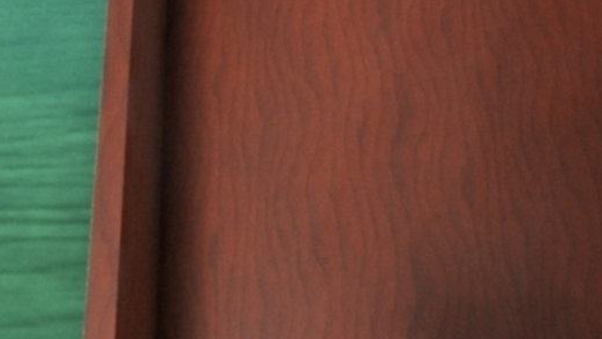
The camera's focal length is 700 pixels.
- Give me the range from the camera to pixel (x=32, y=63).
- 0.269m
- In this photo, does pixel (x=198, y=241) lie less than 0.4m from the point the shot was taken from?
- Yes
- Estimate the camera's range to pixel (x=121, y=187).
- 0.192m
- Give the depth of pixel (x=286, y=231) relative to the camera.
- 0.220m
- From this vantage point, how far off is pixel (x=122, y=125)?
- 0.202m
